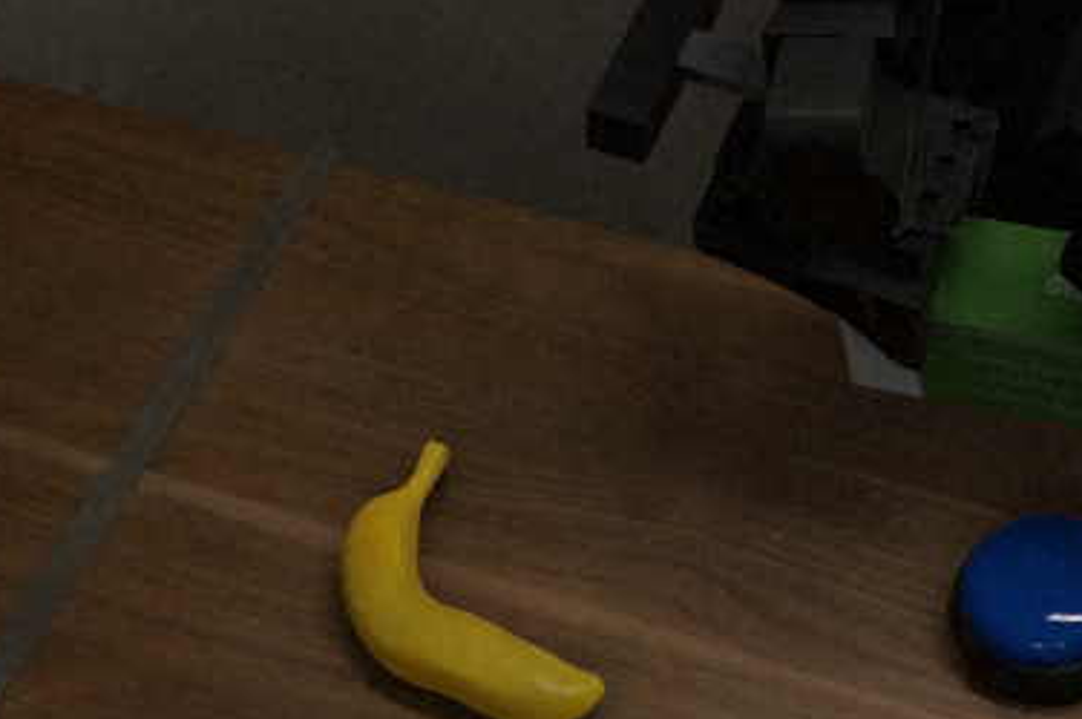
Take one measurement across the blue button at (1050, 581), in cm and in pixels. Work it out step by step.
Physical size ≈ 8.3 cm
Edge pixels: (1050, 514), (1050, 707)
Size in the image = 707 - 514 = 193 px
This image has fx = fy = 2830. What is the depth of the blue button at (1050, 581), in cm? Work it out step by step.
Distance from the camera = focal length × physical size / size in the image = 2830 × 8.3 / 193 = 121.7 cm
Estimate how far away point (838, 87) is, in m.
1.015
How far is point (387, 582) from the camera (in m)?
1.256
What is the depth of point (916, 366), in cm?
121.6
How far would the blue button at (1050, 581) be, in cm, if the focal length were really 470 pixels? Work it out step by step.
Distance from the camera = focal length × physical size / size in the image = 470 × 8.3 / 193 = 20.2 cm
